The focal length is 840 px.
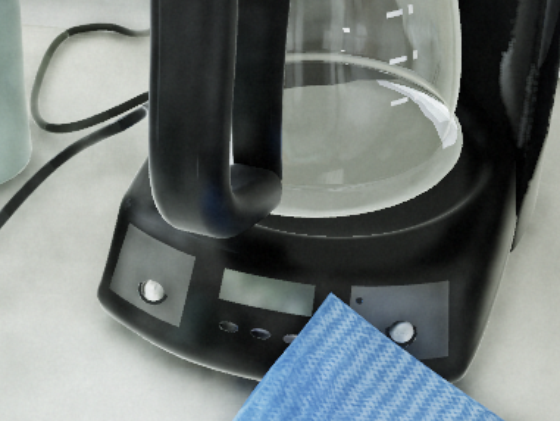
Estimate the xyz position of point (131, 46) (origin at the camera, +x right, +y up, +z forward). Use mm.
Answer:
(-100, 110, 571)

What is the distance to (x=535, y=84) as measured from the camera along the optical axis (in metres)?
0.367

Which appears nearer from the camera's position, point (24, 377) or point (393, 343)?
point (393, 343)

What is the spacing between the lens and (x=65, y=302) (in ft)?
1.197

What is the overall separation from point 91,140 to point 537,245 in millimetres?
210

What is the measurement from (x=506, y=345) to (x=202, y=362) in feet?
0.410

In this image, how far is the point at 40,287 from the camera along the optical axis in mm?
373

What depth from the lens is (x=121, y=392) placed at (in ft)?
1.058

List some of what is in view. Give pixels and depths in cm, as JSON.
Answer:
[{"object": "glass coffee carafe", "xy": [316, 41], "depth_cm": 30.3}]

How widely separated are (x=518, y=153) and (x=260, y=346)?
0.506 ft

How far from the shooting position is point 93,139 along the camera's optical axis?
1.177 feet

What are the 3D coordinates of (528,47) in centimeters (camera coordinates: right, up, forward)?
(10.7, 7.0, 36.2)

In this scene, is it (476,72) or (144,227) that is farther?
(476,72)

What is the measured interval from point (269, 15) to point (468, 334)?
0.137 meters

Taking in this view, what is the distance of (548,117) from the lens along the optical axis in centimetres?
39.3

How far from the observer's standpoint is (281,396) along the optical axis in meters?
0.294

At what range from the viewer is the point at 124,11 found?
596 mm
